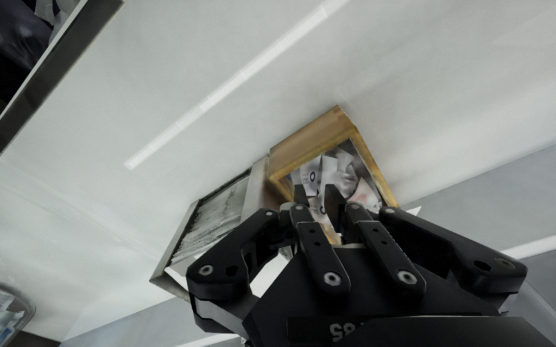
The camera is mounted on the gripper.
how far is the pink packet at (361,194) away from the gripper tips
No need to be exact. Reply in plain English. 7 cm.
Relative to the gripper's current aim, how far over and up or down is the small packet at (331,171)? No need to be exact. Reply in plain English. That's 2 cm to the right and 1 cm up.
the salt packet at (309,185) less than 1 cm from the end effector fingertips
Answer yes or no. No.
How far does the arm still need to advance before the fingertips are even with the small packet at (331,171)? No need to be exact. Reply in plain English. I'd say 3 cm.
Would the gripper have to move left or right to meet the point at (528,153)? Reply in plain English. Right, I think.
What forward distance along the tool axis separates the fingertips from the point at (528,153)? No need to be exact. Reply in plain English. About 8 cm along the axis.
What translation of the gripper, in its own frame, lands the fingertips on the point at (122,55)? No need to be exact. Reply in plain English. Using the gripper's own axes, the move from the fingertips to the point at (122,55) is 17 cm to the left, 11 cm up and 7 cm forward.
